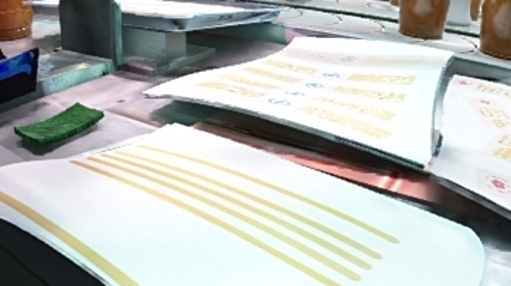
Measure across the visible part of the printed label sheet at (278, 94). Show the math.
Real span ≈ 23.2 cm
Endpoints: (174, 80), (431, 115)
Span in the image = √((431 − 174)² + (115 − 80)²) = 259 px
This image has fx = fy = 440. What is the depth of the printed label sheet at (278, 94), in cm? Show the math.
Depth = focal length × real span ÷ span in the image = 440 × 23.2 ÷ 259 = 39.4 cm
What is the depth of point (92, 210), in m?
0.20
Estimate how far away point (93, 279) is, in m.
0.17
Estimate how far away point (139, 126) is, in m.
0.35
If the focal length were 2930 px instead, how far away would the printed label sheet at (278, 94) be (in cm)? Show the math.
Depth = focal length × real span ÷ span in the image = 2930 × 23.2 ÷ 259 = 262.5 cm
